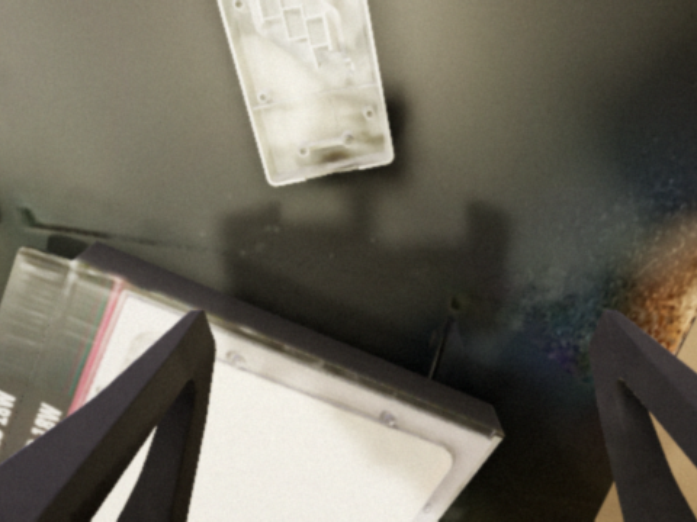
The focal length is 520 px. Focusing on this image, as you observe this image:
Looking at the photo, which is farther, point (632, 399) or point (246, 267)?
point (246, 267)

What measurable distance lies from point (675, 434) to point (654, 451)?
2.0cm

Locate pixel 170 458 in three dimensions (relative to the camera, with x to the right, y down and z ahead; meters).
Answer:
(-0.036, 0.040, 0.108)

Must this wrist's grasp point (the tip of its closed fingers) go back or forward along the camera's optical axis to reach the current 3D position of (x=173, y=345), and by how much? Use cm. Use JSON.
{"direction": "back", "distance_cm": 1.7}

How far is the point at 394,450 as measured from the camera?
29.0 centimetres

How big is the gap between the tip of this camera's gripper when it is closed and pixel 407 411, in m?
0.178

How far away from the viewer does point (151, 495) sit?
0.105 metres

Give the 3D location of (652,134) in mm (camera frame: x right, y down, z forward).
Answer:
(155, -65, 257)

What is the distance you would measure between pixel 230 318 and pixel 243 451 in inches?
3.04

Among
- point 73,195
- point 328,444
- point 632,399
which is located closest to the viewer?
point 632,399

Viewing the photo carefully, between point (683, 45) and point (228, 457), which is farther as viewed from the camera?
point (228, 457)

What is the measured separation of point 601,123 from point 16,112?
281mm

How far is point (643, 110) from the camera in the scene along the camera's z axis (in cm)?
25.2

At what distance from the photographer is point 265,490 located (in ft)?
0.984

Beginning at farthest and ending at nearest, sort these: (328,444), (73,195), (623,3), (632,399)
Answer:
(328,444) > (73,195) > (623,3) > (632,399)

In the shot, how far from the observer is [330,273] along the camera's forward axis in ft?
0.936

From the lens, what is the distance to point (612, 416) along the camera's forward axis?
0.109 meters

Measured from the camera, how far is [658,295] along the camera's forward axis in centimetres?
29.3

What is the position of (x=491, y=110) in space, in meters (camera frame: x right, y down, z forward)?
(0.070, -0.074, 0.252)

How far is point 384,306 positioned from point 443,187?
75 millimetres

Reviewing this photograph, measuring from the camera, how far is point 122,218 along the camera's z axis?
0.894ft

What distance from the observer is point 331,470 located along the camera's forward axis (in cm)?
29.5

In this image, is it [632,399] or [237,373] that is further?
[237,373]

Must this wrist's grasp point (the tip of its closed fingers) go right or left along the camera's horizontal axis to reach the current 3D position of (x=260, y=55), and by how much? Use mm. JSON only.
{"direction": "left", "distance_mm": 52}

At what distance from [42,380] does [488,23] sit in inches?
11.08

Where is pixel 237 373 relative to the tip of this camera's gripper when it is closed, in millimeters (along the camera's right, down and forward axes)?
(-69, 42, 148)

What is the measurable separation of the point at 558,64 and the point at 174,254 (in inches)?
8.45
